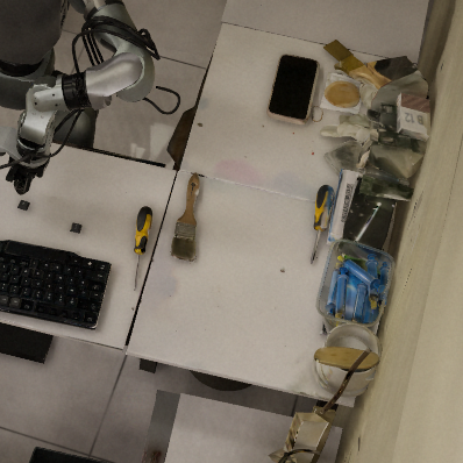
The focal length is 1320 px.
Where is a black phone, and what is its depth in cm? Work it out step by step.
Location: (286, 102)
Opposite edges: (272, 84), (313, 93)
Size in pixels = √((313 − 272)² + (93 − 84)²) = 42 px
Real size ≈ 8.0 cm
Distance from the camera = focal length × real size ÷ size in pixels = 1320 × 8.0 ÷ 42 = 251.4 cm
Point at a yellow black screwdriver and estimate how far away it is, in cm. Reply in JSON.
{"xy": [140, 246], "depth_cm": 225.3}
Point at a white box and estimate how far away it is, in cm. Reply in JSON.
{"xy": [341, 213], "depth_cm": 229.6}
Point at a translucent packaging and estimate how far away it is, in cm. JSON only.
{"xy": [384, 133], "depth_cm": 231.9}
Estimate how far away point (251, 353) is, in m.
2.17
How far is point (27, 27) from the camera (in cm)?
220.5
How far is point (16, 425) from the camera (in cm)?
286.4
